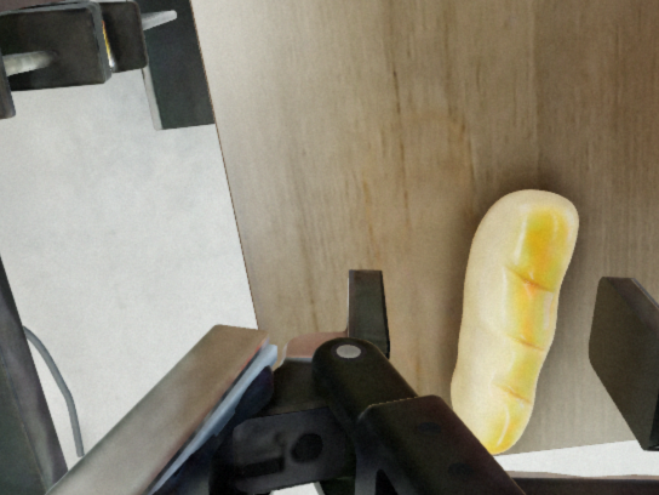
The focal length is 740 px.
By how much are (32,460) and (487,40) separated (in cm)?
19.4

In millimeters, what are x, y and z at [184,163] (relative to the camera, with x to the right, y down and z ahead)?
(-193, -112, 994)

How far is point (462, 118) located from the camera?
0.25 metres

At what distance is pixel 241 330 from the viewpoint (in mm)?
120

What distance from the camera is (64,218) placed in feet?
3.38

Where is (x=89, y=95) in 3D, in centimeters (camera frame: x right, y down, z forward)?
(-31.0, -19.6, 96.5)

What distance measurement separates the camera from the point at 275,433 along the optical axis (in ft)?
0.38

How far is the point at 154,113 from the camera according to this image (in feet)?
2.92

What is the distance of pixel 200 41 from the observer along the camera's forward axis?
0.783ft

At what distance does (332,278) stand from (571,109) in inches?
3.93

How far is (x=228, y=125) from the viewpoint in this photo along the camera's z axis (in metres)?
0.25

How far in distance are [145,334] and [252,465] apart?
101.3cm

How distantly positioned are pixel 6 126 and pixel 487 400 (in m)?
0.90

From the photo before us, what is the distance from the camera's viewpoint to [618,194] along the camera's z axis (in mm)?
255

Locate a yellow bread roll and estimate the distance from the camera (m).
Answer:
(482, 383), 0.257 m

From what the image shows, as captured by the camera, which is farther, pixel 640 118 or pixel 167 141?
pixel 167 141

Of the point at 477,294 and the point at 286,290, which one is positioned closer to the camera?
the point at 477,294

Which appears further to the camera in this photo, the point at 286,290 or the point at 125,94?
the point at 125,94
